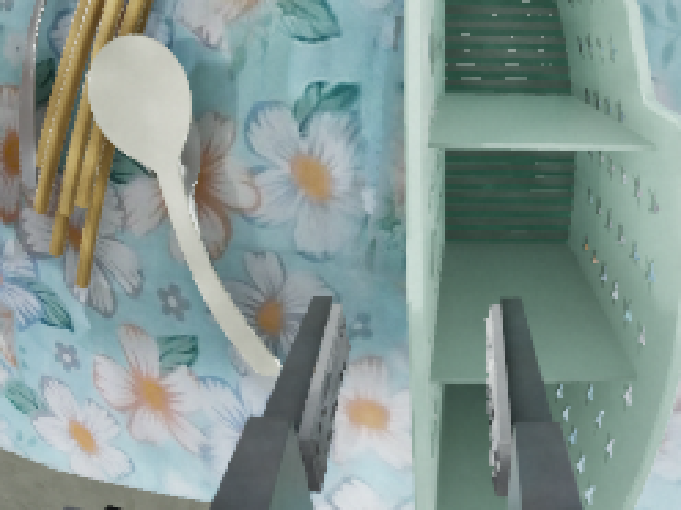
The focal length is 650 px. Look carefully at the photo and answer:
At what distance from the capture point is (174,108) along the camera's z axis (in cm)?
27.7

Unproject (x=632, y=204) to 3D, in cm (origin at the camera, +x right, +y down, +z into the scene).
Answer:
(8.4, -1.4, 17.4)

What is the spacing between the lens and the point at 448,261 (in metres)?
0.26

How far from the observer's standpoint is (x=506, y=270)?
248 mm

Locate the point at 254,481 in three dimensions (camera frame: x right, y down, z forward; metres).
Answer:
(-0.013, 0.033, 0.091)

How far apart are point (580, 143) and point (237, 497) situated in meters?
0.11

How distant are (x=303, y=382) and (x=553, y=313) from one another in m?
0.12

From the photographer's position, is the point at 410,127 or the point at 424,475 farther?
the point at 424,475

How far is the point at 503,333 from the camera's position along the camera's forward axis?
0.398ft

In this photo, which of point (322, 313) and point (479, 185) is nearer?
point (322, 313)

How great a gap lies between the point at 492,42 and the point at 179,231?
157 millimetres

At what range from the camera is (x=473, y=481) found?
22.8 centimetres

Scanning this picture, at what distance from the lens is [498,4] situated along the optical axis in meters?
0.25

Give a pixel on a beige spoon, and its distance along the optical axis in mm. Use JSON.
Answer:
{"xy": [160, 102], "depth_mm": 280}

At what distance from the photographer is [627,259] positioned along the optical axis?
0.595 ft

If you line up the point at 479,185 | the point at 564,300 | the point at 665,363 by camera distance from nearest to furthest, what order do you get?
the point at 665,363
the point at 564,300
the point at 479,185

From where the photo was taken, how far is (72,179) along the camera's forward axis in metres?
0.30

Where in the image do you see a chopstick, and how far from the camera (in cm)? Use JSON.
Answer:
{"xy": [81, 146], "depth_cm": 29.6}

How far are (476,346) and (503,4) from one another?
5.75 inches
